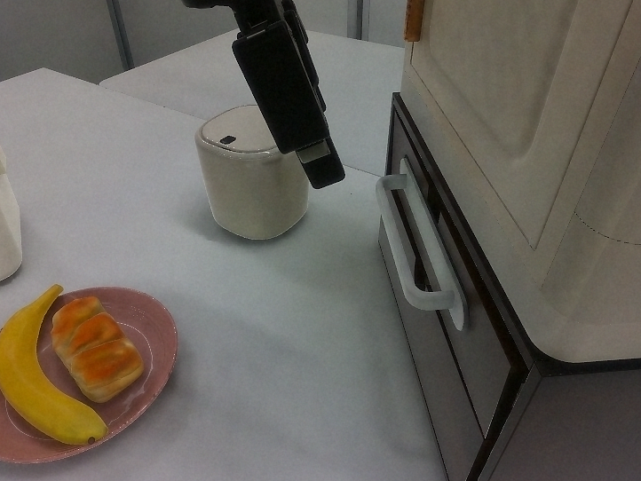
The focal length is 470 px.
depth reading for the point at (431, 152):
387 mm
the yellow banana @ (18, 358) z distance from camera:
443 mm
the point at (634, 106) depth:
162 mm
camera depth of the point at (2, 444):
405 mm
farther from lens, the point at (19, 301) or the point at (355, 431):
The point at (19, 301)
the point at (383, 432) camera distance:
428 mm
